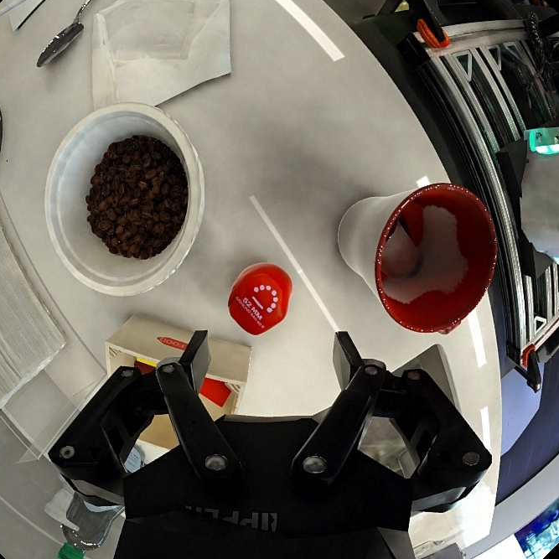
Operator: Jaw opening for the red ball located at column 256, row 288?
Robot: 57 millimeters
